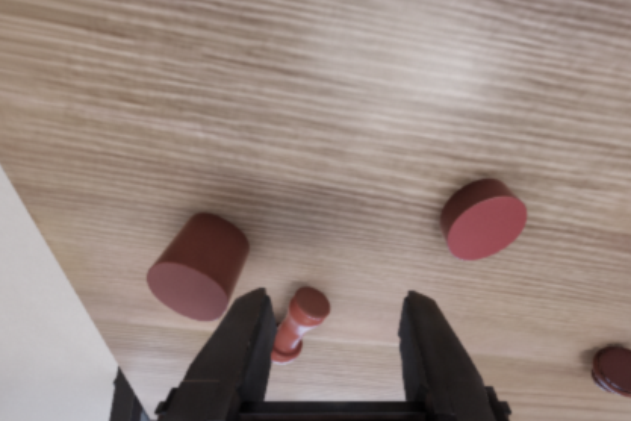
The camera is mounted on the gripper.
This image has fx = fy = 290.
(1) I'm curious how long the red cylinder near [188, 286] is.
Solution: about 2.0 in
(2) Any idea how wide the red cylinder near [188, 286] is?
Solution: about 1.4 in
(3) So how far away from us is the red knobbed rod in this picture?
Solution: about 6.7 in
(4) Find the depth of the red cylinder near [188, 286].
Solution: about 5.1 in
